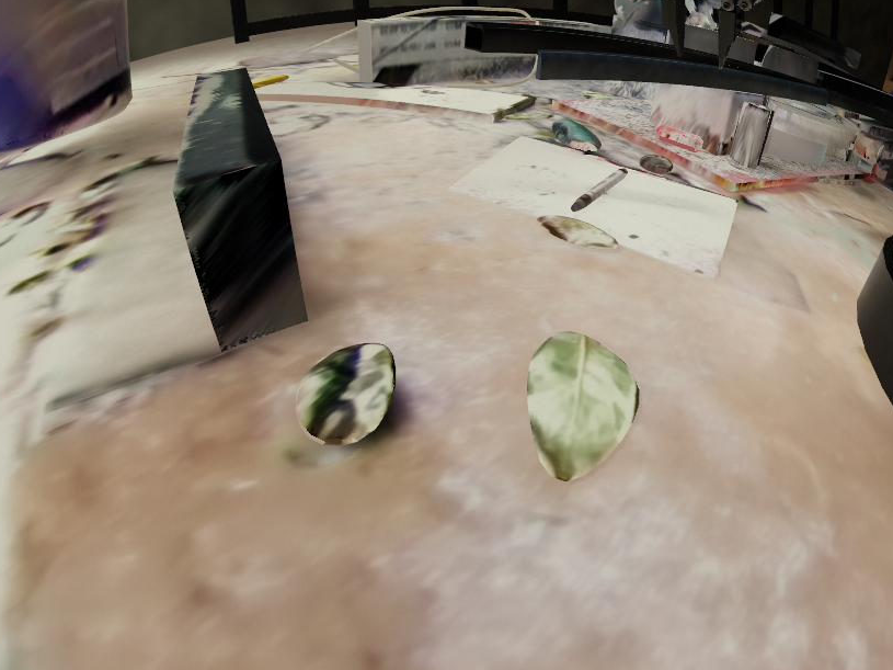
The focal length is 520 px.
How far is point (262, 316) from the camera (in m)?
0.271
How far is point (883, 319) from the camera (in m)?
0.205
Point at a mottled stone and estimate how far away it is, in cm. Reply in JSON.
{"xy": [359, 402], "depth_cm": 22.9}
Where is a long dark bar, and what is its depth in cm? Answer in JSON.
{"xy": [640, 71], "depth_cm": 41.1}
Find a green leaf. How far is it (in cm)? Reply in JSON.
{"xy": [575, 394], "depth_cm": 24.9}
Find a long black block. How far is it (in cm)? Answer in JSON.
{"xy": [232, 231], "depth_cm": 22.9}
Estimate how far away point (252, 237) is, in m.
0.237
